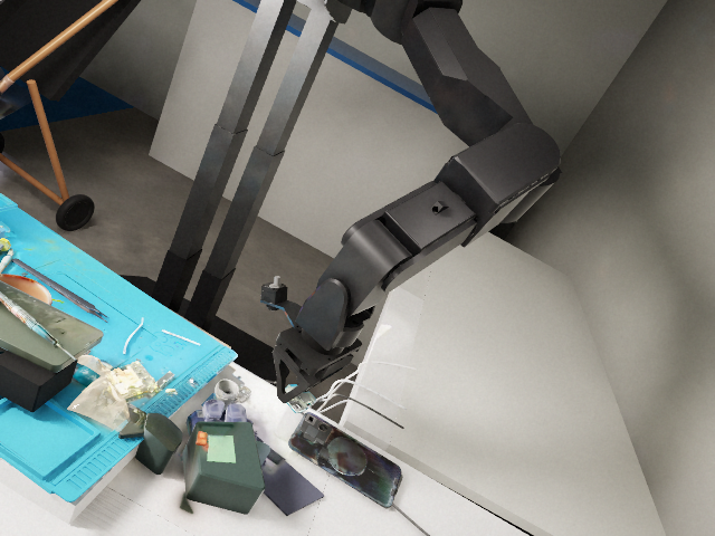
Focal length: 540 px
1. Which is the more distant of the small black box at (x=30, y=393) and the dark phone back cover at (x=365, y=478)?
dark phone back cover
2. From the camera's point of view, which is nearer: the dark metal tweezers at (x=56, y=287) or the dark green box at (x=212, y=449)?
dark green box
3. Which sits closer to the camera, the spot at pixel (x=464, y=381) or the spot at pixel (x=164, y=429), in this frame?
spot at pixel (x=164, y=429)
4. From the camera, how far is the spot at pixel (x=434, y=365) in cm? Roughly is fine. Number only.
103
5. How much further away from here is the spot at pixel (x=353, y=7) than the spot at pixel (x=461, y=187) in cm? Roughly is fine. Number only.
24
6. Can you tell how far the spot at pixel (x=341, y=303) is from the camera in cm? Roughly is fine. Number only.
60
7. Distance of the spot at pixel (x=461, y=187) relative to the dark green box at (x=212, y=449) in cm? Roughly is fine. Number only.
41
